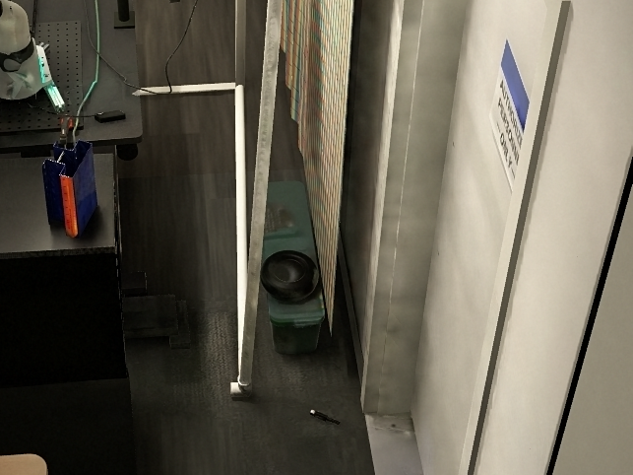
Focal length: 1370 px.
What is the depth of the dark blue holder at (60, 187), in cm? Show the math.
Actual span ≈ 20.8 cm
Edges: (66, 148), (74, 237)
Apparent span = √((74 - 66)² + (237 - 148)²) = 89 px
Depth = focal length · actual span / apparent span = 1370 · 20.8 / 89 = 320.2 cm
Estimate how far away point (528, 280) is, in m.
2.096
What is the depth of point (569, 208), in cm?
185.8
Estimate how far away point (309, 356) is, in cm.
414.7
